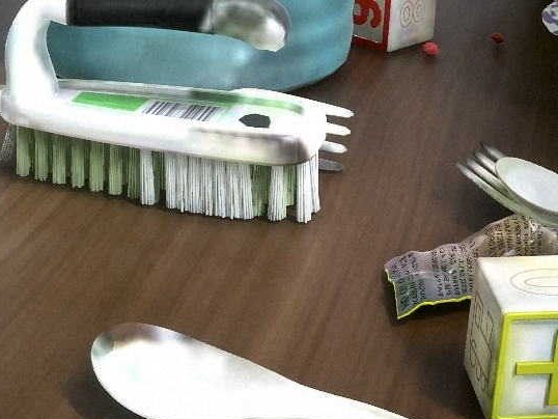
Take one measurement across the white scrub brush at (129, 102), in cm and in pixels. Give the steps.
Physical span ≈ 10.3 cm
Edges: (0, 96), (325, 113)
Span in the image = sqrt((325 - 0)^2 + (113 - 96)^2) = 325 px
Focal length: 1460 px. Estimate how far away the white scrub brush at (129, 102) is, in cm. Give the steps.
Distance from the camera = focal length * physical span / span in the image = 1460 * 10.3 / 325 = 46.3 cm
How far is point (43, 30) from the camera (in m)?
0.46
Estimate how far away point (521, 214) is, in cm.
42.0
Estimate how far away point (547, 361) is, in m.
0.34
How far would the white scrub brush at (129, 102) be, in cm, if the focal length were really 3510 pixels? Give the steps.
Distance from the camera = focal length * physical span / span in the image = 3510 * 10.3 / 325 = 111.2 cm
